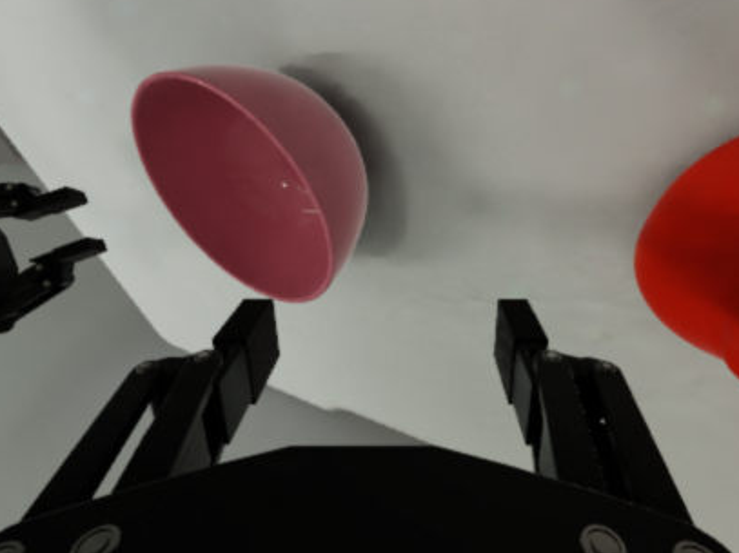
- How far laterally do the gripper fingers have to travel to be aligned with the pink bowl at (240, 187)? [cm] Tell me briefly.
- Around 11.6 centimeters to the left.
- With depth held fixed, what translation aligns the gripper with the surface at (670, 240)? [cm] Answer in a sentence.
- Move the gripper 9.5 centimeters to the right and 1.3 centimeters up.
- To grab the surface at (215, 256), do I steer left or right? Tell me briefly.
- Left for the surface at (215, 256).
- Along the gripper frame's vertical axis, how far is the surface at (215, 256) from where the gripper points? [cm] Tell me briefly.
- Go 4.7 centimeters down.
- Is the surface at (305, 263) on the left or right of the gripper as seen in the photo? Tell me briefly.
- Left, that's it.
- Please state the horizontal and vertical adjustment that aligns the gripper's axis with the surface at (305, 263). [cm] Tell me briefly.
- Go 6.5 centimeters to the left and 5.2 centimeters down.
